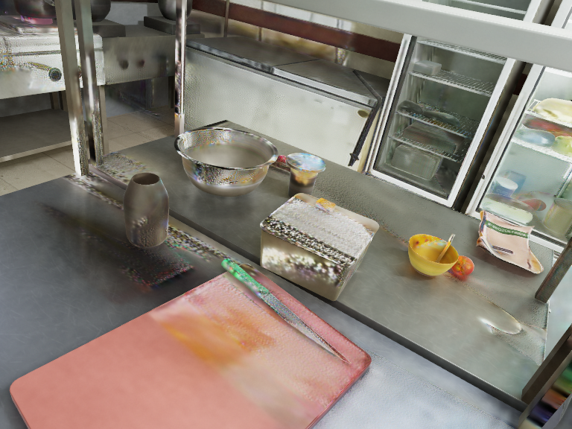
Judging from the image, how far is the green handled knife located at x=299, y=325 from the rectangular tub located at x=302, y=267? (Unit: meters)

~0.124 m

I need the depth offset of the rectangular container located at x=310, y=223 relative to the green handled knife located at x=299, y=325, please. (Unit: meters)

~0.119 m

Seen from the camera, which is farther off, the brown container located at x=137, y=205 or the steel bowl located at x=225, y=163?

the steel bowl

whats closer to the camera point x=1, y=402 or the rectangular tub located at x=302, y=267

point x=1, y=402

